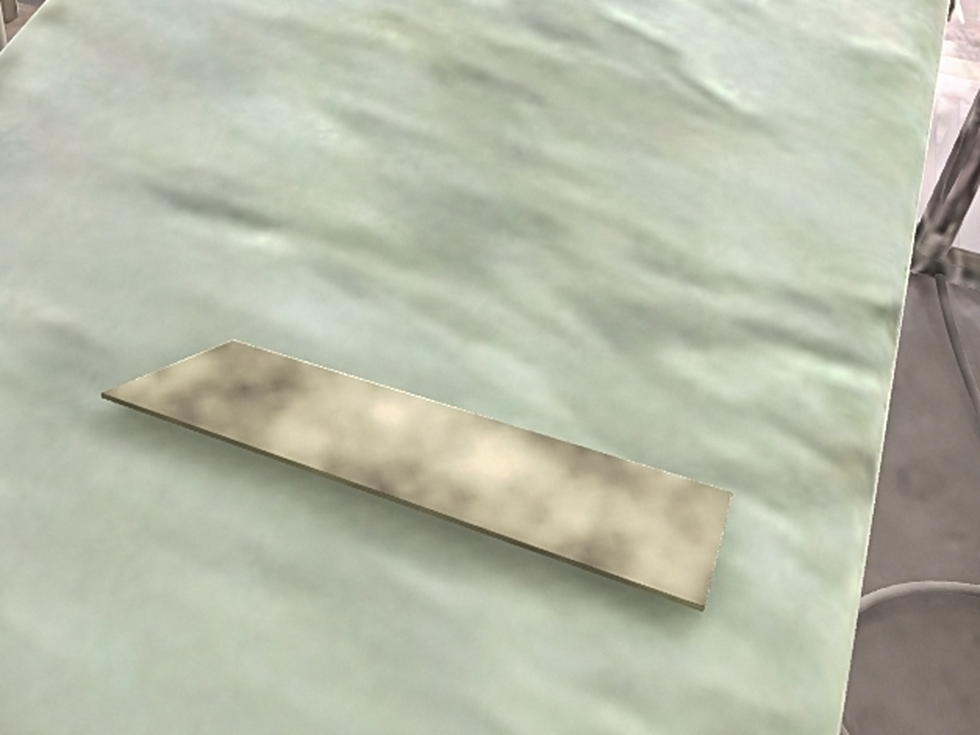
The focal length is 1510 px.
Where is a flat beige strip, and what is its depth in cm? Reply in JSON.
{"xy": [552, 509], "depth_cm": 14.0}
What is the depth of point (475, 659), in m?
0.131
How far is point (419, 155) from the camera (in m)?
0.176
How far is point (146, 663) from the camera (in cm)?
12.9
